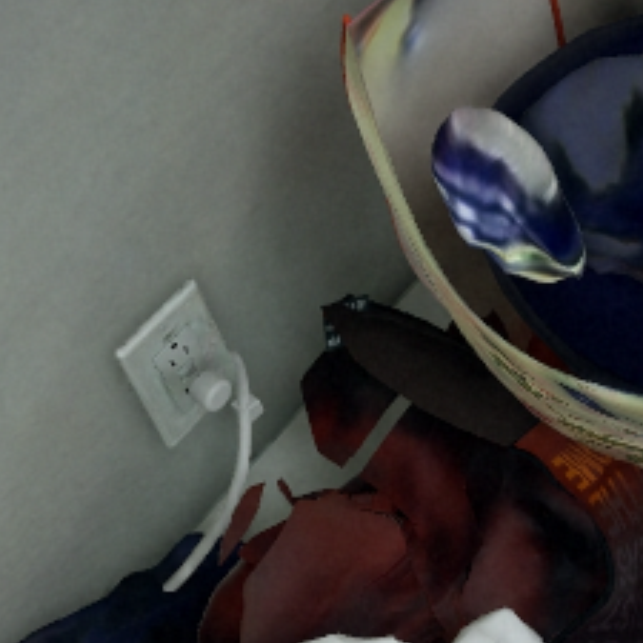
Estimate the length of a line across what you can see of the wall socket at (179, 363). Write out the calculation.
Actual size ≈ 6.8 cm
Edges: (141, 402), (216, 327)
Size in pixels = √((216 − 141)² + (402 − 327)²) = 106 px
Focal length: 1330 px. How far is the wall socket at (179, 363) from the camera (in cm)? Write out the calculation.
Depth = focal length × actual size / size in pixels = 1330 × 6.8 / 106 = 85.3 cm
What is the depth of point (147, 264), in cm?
78.2
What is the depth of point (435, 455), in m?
0.83
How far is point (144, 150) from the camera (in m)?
0.73
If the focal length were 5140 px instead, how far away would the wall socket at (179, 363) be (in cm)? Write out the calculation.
Depth = focal length × actual size / size in pixels = 5140 × 6.8 / 106 = 329.7 cm
